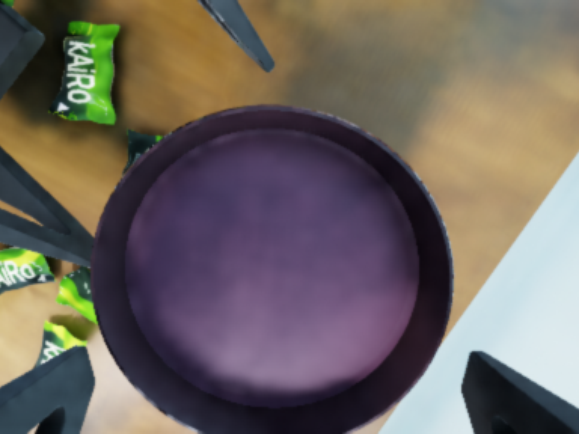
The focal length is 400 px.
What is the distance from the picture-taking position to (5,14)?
14.1 cm

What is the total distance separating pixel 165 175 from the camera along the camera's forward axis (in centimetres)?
10.7

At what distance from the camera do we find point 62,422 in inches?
3.62

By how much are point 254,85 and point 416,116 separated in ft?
0.257

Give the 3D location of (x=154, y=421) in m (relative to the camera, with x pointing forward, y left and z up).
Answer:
(0.226, 0.078, -0.117)

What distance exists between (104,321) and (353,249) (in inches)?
2.77

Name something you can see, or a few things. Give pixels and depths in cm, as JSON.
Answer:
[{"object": "purple lid", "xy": [285, 246], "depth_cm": 11.3}, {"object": "green candy", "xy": [80, 82], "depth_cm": 17.7}]

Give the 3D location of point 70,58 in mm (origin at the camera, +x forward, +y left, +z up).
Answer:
(175, 99, 72)

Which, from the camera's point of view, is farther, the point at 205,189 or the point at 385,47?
the point at 385,47

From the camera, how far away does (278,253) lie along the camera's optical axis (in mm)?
113

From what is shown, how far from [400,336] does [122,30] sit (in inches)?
6.95

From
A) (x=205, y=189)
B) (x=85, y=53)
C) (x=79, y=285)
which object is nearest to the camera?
(x=205, y=189)

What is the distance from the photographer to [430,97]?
7.57 inches

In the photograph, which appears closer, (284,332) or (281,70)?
(284,332)

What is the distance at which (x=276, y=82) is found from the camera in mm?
189

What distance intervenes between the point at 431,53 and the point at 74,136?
0.574 feet

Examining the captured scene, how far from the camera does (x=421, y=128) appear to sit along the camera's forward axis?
0.195 meters

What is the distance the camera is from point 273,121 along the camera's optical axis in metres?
0.100
